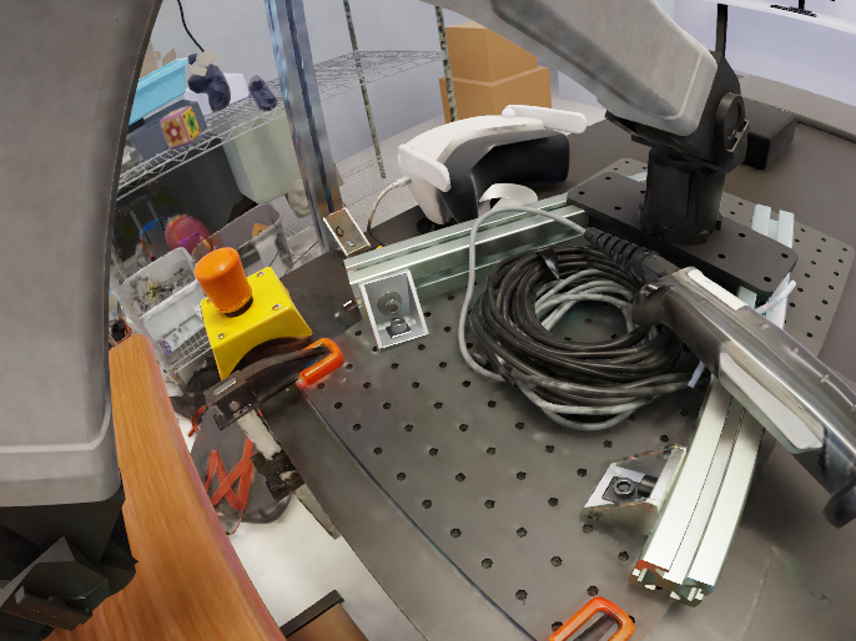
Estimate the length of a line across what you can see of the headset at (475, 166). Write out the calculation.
Real size ~ 18.1 cm
Edges: (408, 187), (568, 139)
Size in the image = sqrt((568 - 408)**2 + (187 - 139)**2) = 167 px
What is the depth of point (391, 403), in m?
0.312
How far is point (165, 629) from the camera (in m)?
0.189
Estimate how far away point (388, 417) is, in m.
0.304
